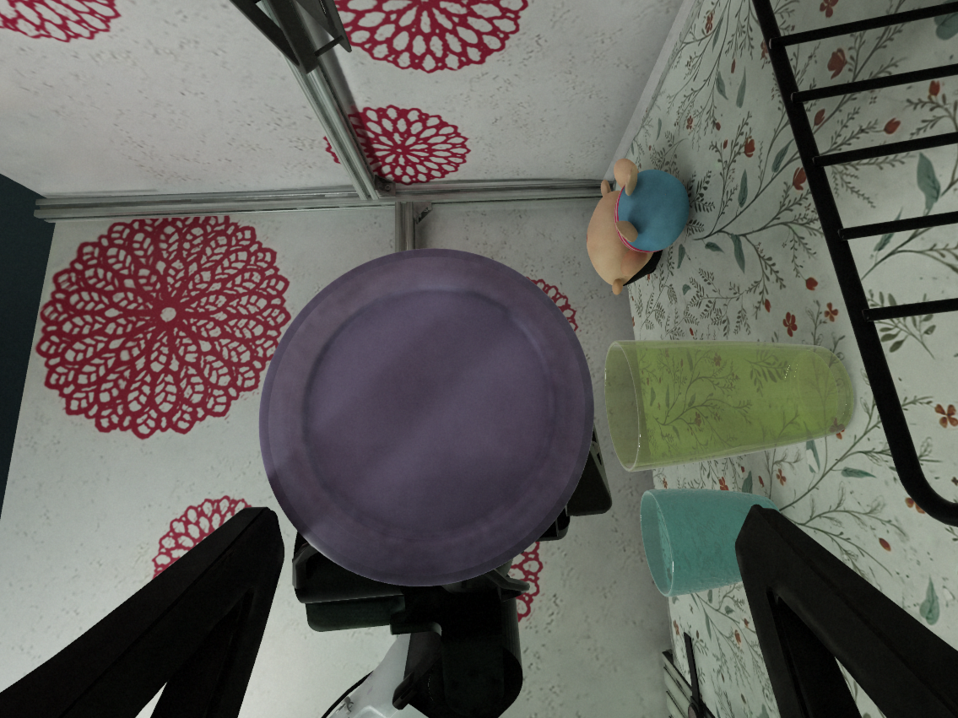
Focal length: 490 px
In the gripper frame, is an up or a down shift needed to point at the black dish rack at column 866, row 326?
Up.

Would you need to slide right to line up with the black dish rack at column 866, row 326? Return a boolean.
True

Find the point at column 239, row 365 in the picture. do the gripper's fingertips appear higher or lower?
Lower.

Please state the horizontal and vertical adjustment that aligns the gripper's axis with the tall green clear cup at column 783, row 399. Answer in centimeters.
15.9 cm to the right, then 10.6 cm down.

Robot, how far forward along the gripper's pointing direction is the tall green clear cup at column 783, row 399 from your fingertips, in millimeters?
164 mm.

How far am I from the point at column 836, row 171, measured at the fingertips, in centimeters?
31.8 cm.

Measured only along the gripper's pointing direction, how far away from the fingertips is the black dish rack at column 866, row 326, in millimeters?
51 mm.

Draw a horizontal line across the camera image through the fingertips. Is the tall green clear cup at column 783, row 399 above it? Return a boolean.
True.

